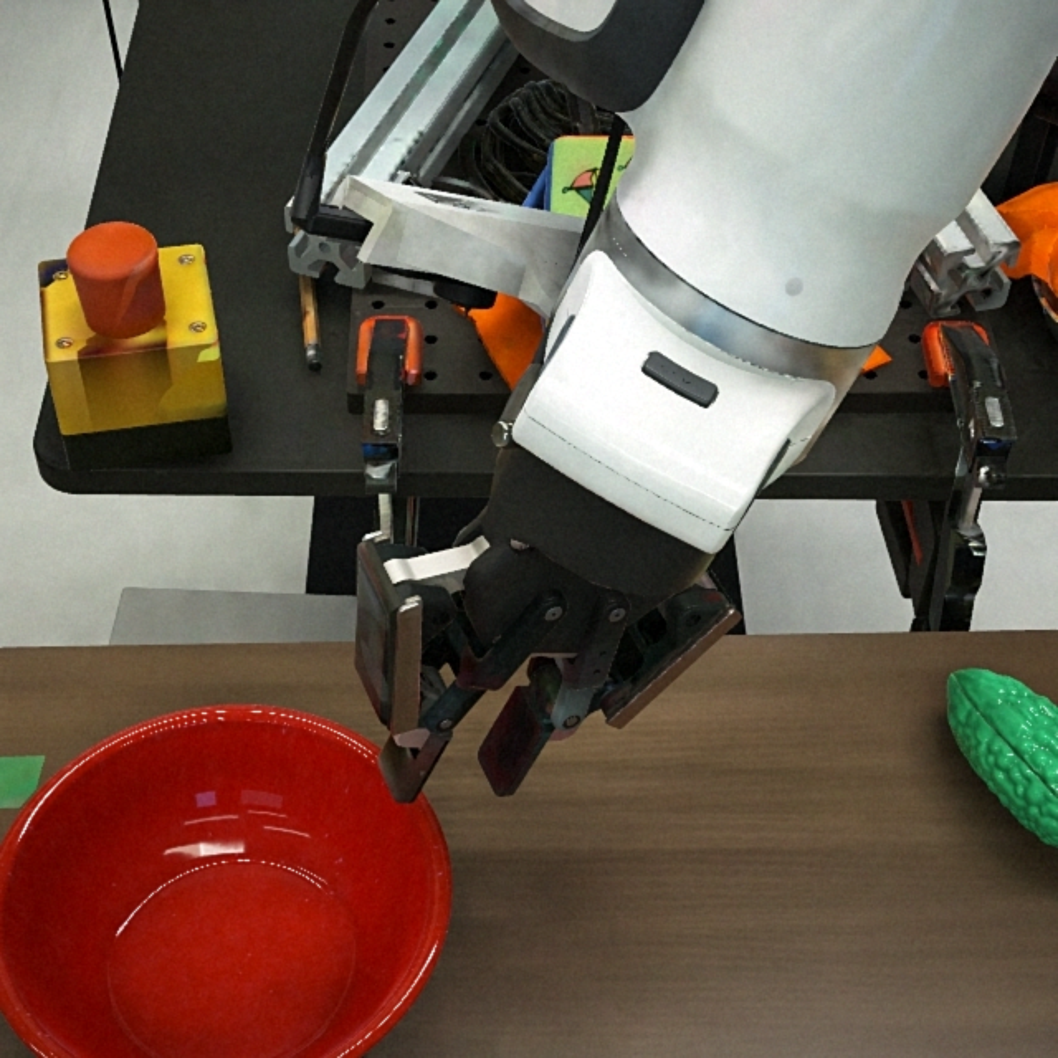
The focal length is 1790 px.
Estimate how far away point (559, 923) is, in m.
0.669
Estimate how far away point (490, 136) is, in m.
0.920
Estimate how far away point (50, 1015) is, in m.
0.600
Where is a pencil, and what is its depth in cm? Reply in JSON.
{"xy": [309, 295], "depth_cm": 86.8}
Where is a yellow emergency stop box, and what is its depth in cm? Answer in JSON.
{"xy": [136, 362], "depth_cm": 75.2}
